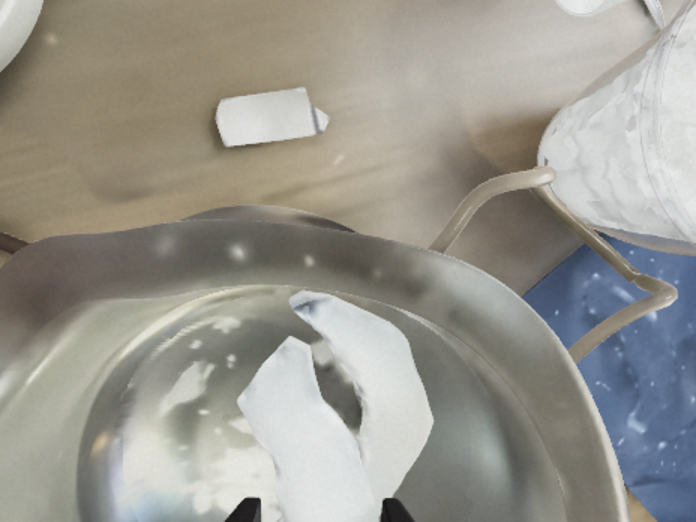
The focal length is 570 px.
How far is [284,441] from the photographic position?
9.6 centimetres

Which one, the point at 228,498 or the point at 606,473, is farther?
the point at 228,498

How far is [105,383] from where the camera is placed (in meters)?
0.133

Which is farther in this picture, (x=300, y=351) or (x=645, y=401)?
(x=645, y=401)

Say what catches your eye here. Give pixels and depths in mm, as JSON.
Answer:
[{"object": "long curved strip", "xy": [383, 401], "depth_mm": 137}, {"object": "small white block", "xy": [261, 126], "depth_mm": 231}]

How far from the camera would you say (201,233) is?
9.0cm

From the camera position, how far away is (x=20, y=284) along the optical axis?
0.309ft

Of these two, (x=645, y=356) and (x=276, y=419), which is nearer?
(x=276, y=419)

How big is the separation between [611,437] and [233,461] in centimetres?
18.8

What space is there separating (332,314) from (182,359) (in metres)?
0.046

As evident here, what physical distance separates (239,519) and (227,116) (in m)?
0.171

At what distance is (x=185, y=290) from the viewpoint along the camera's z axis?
9.5 centimetres

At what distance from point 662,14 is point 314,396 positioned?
248mm

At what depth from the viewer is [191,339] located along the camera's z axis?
148 millimetres

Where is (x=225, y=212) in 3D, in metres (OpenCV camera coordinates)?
(-0.042, -0.016, 0.195)

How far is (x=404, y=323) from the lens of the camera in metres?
0.143

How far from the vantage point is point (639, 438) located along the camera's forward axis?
261 millimetres

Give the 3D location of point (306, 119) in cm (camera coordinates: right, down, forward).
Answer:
(-1.7, -5.8, 23.5)
